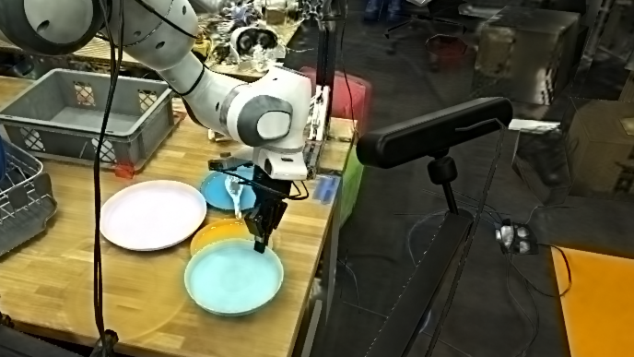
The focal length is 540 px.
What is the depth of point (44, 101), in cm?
155.4
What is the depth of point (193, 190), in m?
1.30
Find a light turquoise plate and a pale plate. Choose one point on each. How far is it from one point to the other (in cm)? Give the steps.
Light turquoise plate: pixel (235, 267), depth ≈ 104.3 cm
Pale plate: pixel (161, 200), depth ≈ 129.3 cm
Difference in the image plane ≈ 24.3 cm
Depth difference = 129.3 − 104.3 = 25.0 cm
Total distance = √(difference in the image plane² + depth difference²) = √(24.3² + 25.0²) = 34.9 cm
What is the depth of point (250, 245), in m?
1.08
